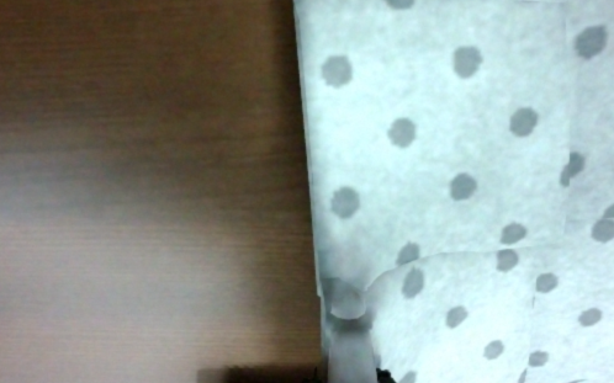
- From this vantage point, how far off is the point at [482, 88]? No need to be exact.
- 9 centimetres.
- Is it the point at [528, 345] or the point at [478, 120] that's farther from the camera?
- The point at [528, 345].
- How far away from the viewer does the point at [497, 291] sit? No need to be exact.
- 11 centimetres.
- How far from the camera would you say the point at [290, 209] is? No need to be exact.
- 12 centimetres.
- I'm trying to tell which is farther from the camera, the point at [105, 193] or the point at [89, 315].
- The point at [89, 315].
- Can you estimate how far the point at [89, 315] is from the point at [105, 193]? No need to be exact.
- 6 centimetres.
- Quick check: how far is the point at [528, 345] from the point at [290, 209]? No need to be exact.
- 10 centimetres.
